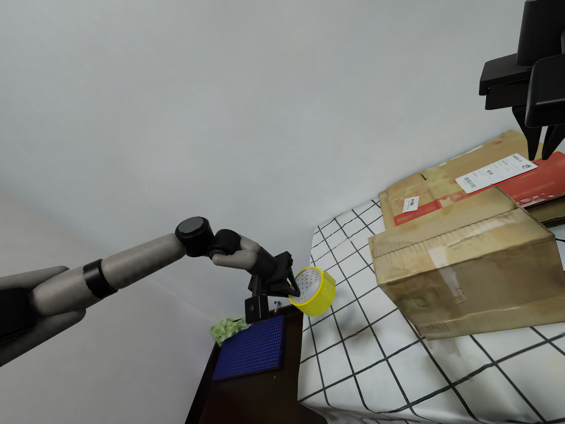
From where this photo was taken, how far away is the brown cardboard box at pixel <499, 261>, in centimetres?
=> 27 cm
Depth estimate for the blue plastic grid mat at pixel <266, 344>, please. (in centimetres)
=> 135 cm
At what distance from the camera does the green cloth at pixel <228, 332> appear, in centimetres?
=> 160 cm
